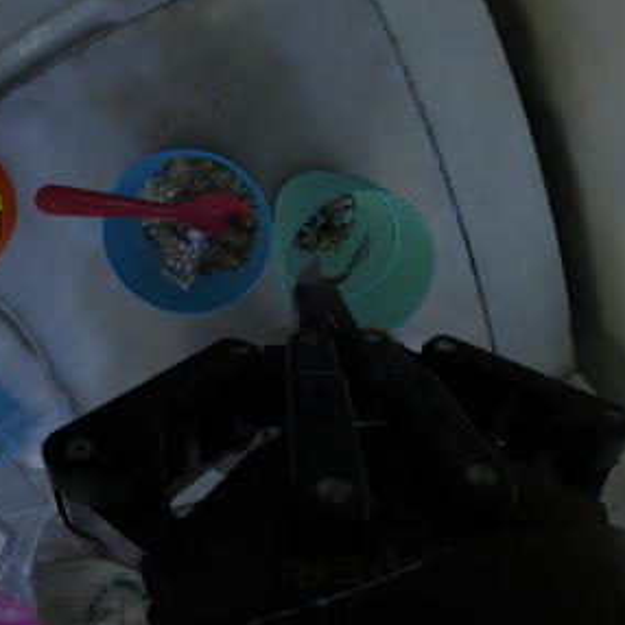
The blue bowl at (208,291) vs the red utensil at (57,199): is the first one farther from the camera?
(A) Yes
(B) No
(A)
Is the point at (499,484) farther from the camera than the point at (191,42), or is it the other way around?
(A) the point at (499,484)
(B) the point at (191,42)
(B)
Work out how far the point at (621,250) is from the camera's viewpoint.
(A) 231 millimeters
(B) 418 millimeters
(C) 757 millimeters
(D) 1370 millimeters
(B)
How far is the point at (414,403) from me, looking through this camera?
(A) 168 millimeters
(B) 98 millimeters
(B)
